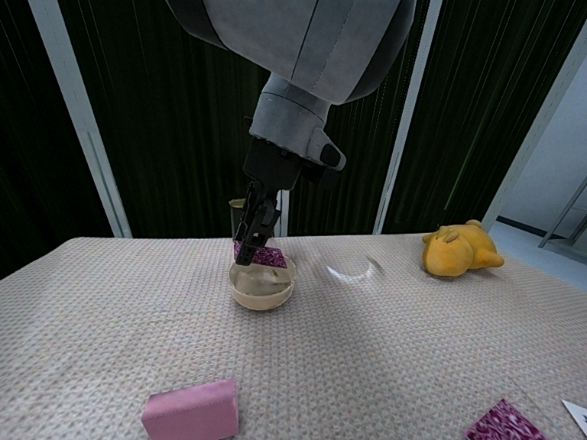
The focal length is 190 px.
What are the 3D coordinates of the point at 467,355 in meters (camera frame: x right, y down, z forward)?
(0.254, 0.198, 0.277)

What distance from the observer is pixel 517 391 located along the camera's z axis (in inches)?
9.42

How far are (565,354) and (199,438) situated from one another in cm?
51.3

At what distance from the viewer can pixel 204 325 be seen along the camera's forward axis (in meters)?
0.290

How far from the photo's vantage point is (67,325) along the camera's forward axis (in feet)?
0.902

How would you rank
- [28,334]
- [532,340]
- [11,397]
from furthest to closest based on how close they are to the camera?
[532,340], [28,334], [11,397]

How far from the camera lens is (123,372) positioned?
0.228 meters

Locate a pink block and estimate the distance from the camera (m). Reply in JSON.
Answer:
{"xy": [220, 412], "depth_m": 0.165}

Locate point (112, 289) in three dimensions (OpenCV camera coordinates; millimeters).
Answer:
(-325, 124, 341)

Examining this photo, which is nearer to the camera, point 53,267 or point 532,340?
point 532,340

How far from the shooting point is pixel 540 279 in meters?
0.460

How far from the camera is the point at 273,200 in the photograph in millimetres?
240

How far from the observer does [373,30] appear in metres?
0.116

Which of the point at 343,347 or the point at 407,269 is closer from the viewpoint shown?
the point at 343,347

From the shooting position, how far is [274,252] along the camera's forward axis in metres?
0.339

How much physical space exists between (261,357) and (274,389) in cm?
4.0

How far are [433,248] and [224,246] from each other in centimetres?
49.9

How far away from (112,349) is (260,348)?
193mm

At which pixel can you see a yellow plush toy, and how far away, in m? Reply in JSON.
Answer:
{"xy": [453, 259], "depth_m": 0.397}
